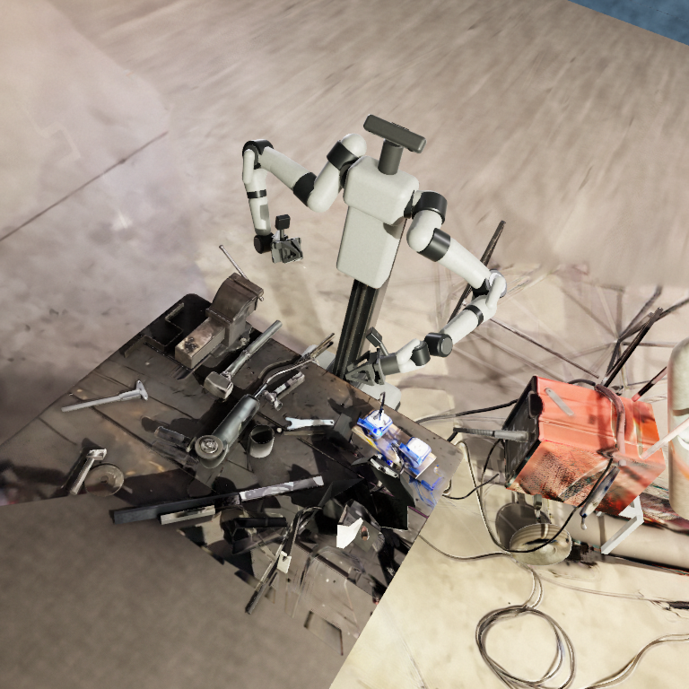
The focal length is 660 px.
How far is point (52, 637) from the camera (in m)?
1.402
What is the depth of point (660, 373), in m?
2.280
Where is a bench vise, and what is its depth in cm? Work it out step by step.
Position in the image: (230, 300)
Endpoints: (222, 353), (234, 282)
Span in pixels = sqrt((234 - 222)**2 + (353 - 282)**2) = 72 px
Actual span ~ 21.3 cm
Depth = focal length * actual span / span in pixels = 660 * 21.3 / 72 = 195.2 cm
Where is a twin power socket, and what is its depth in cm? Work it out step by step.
Position in the image: (420, 459)
Endpoints: (363, 418), (427, 466)
Span in pixels = sqrt((427 - 363)**2 + (466 - 418)**2) = 80 px
Actual span ~ 22.2 cm
Depth = focal length * actual span / span in pixels = 660 * 22.2 / 80 = 183.2 cm
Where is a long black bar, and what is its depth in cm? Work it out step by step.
Position in the image: (161, 508)
Endpoints: (114, 518), (238, 498)
Span in pixels = sqrt((238 - 114)**2 + (518 - 498)**2) = 126 px
Actual span ~ 29.8 cm
Depth = focal length * actual span / span in pixels = 660 * 29.8 / 126 = 156.1 cm
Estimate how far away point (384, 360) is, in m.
1.740
